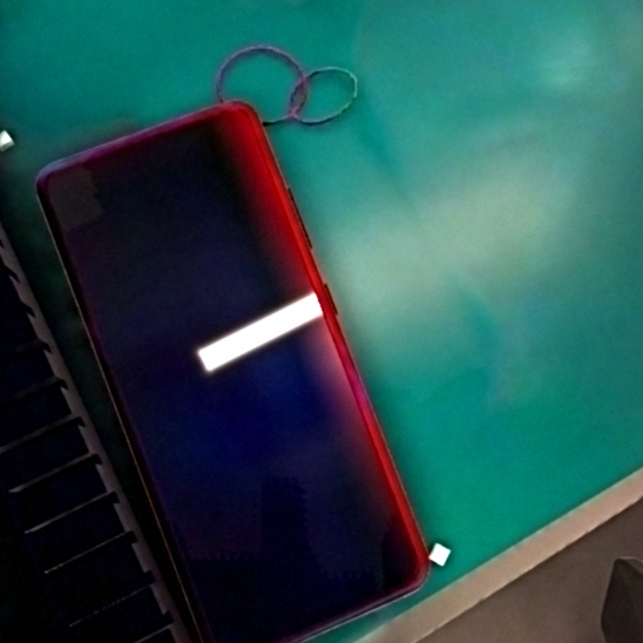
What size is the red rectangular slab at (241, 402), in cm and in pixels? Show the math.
True span ≈ 17.1 cm
Edge pixels: (140, 131), (327, 629)
Apparent span = √((327 - 140)² + (629 - 131)²) = 532 px
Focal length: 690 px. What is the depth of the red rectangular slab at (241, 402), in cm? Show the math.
Depth = focal length × true span / apparent span = 690 × 17.1 / 532 = 22.2 cm
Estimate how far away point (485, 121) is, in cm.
25.1
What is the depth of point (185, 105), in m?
0.248
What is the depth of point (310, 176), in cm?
24.5
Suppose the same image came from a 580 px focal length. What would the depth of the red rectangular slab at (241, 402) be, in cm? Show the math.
Depth = focal length × true span / apparent span = 580 × 17.1 / 532 = 18.6 cm
